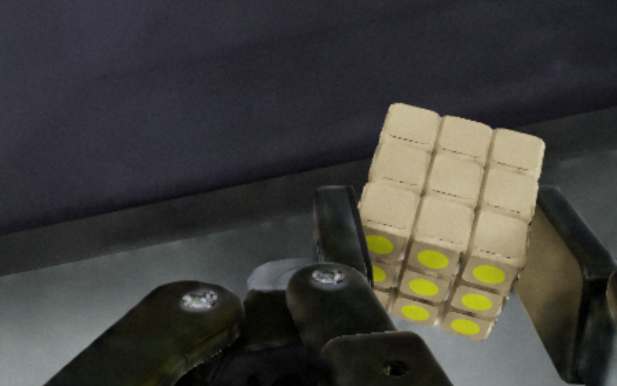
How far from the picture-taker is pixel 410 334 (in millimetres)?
100

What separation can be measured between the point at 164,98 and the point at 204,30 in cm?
3.6

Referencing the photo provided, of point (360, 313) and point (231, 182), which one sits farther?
point (231, 182)

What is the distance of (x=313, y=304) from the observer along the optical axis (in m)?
0.11

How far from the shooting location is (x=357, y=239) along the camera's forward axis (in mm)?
140

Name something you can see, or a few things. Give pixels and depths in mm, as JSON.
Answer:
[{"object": "puzzle cube", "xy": [459, 278], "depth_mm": 157}]

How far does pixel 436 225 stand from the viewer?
0.494 feet

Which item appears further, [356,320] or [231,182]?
[231,182]

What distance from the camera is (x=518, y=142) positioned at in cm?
16.3

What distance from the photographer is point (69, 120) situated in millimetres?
340

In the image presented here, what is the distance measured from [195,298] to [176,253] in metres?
0.18

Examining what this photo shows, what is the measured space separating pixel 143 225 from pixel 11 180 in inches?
2.87

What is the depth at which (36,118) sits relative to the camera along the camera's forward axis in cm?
34.4

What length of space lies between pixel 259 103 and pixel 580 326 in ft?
0.68

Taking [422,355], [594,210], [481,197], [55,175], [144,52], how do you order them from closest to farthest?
1. [422,355]
2. [481,197]
3. [594,210]
4. [55,175]
5. [144,52]

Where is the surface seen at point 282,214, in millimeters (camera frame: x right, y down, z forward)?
(-9, 7, 280)

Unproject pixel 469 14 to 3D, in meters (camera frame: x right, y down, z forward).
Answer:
(0.061, -0.067, 0.325)

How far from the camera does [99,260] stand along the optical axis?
0.29 meters
